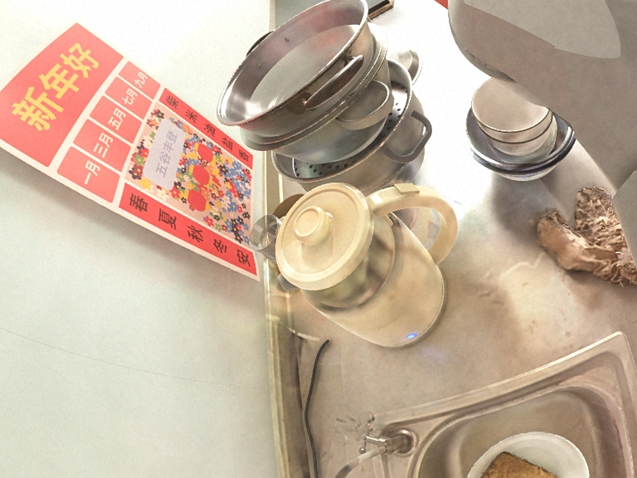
What is the depth value of the steel pot seen at x=330, y=144 (inches)? No need to be exact. Digits only. 17
i need the depth for the brown crumpled rag seen at x=612, y=253
Report lengths in inches. No need to be exact. Digits only. 11
Depth reading at the spot at pixel x=440, y=209 (inches)? No need to be exact. Digits only. 13
Could you tell me how far apart the steel pot seen at x=330, y=144 and the brown crumpled rag seen at x=612, y=253 really are (inches)? No need to be exact. Digits only. 16
Can you measure the white bowl seen at x=524, y=149 to the silver metal pot seen at x=324, y=45 (inches)? No need to be exact. Digits only. 13
i need the depth for the spot at pixel x=96, y=460
Report lengths in inches. No need to be exact. Digits only. 9
